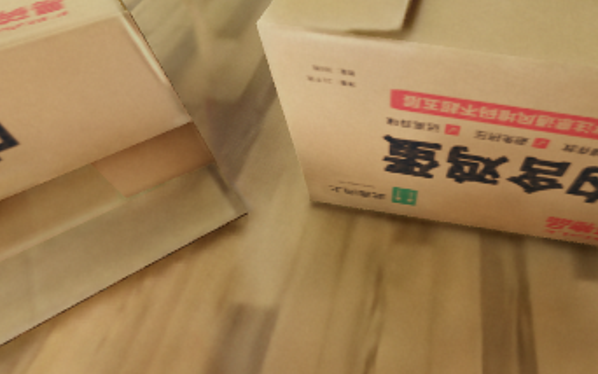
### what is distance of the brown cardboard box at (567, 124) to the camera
0.342m.

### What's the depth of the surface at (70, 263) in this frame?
Roughly 0.676m from the viewpoint.

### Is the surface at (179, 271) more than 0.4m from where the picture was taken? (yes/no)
yes

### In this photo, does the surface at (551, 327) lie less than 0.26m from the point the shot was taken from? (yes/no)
no

